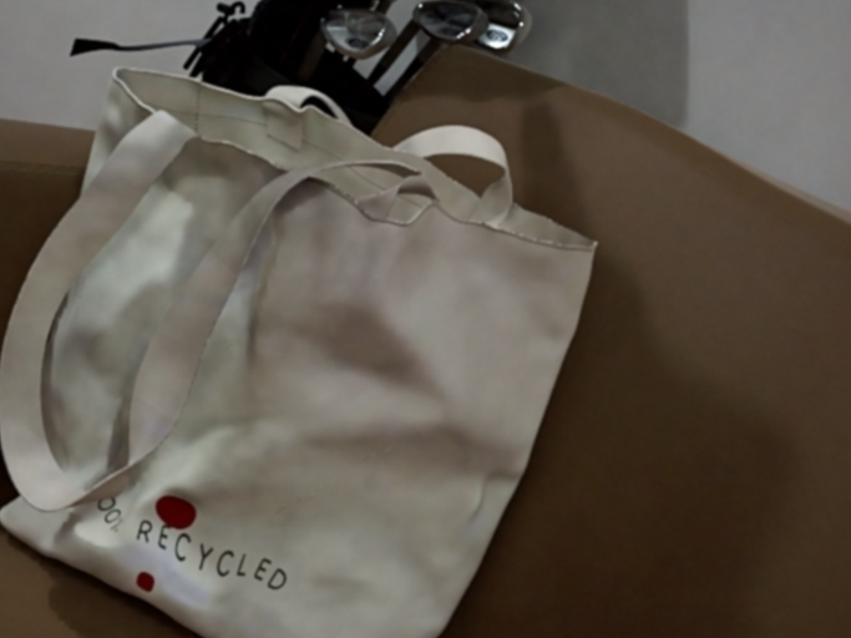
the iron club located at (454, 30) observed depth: 784 mm
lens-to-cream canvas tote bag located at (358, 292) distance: 472 mm
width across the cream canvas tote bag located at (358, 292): 329 mm
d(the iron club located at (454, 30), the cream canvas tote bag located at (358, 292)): 398 mm
